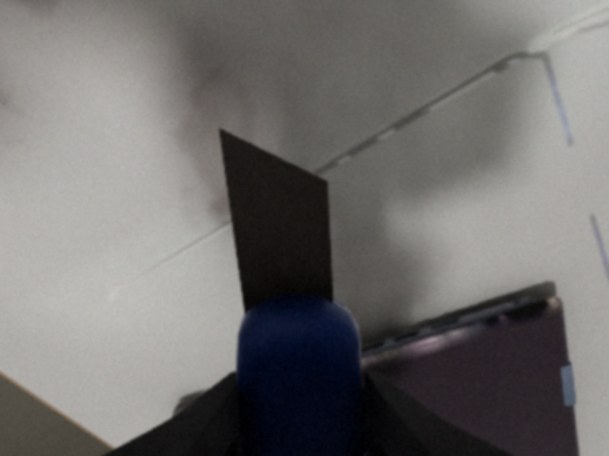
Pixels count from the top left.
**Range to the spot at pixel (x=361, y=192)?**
21.5 cm

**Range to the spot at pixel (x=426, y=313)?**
25.9 cm

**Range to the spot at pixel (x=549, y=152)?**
21.0 cm

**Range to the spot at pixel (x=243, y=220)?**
8.2 cm

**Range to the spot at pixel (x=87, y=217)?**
21.3 cm

